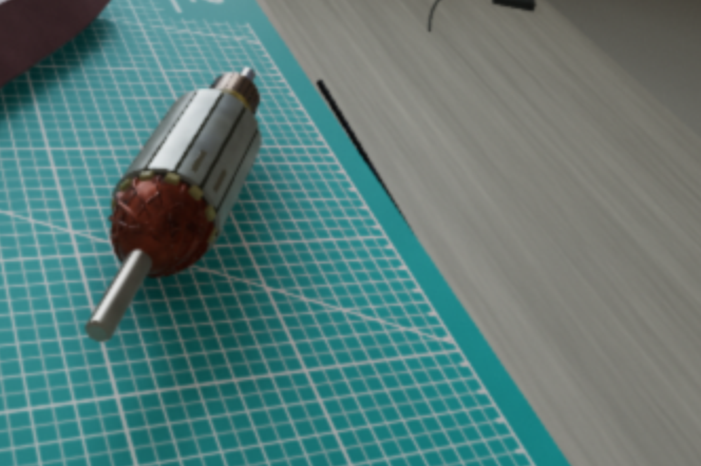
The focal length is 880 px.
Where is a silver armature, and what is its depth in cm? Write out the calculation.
Location: (197, 169)
Endpoints: (126, 172), (219, 236)
Span in pixels = sqrt((219 - 126)^2 + (236 - 172)^2) = 113 px
Actual span ≈ 3.1 cm
Depth = focal length * actual span / span in pixels = 880 * 3.1 / 113 = 24.1 cm
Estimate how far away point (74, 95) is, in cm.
30.8
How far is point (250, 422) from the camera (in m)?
0.22
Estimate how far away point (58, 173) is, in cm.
27.2
